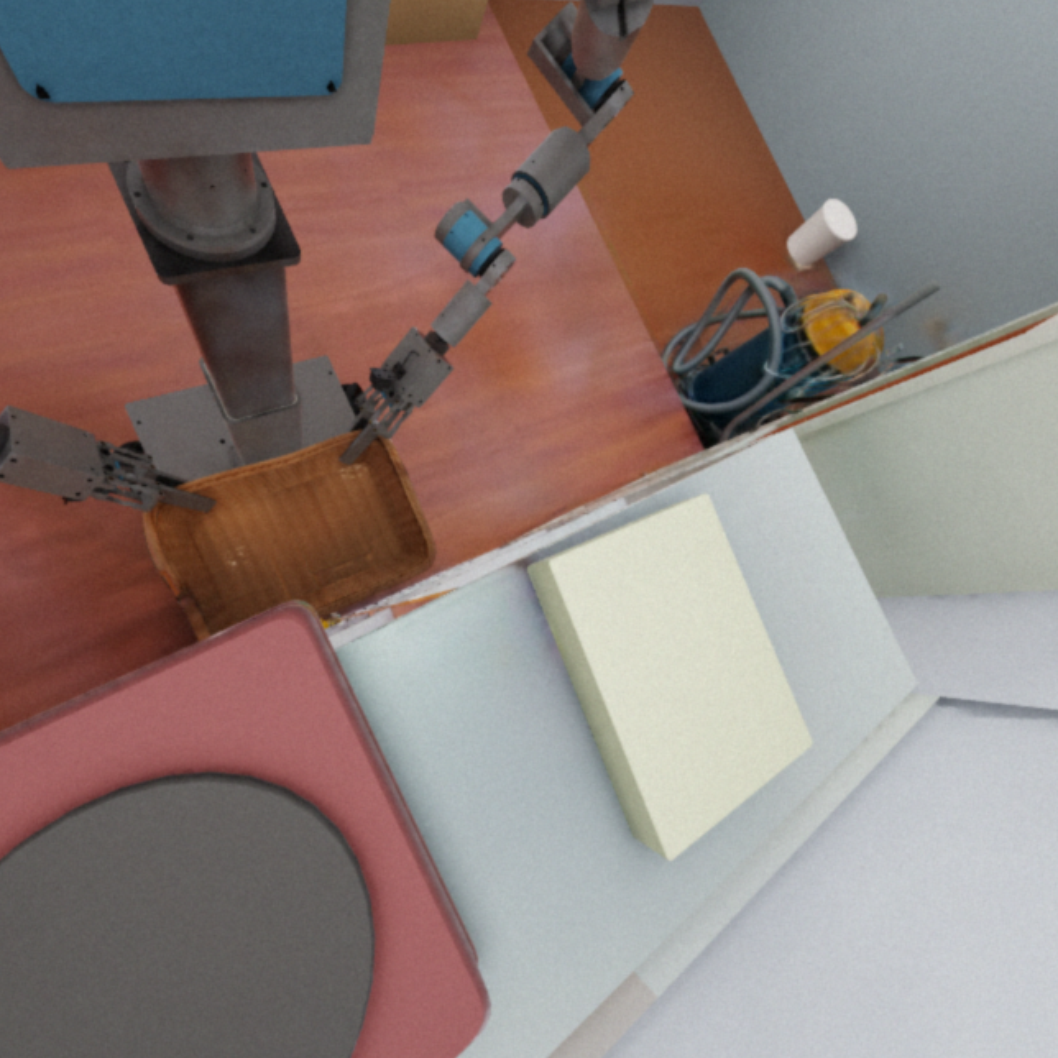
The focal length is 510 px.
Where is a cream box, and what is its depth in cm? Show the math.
Location: (700, 700)
Opposite edges: (613, 529), (732, 811)
Apparent size = √((732 − 613)² + (811 − 529)²) = 306 px
Actual size ≈ 22.2 cm
Depth = focal length × actual size ÷ apparent size = 510 × 22.2 ÷ 306 = 37.0 cm
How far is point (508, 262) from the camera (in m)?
0.70
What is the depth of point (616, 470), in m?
2.30
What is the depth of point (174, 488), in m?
0.68
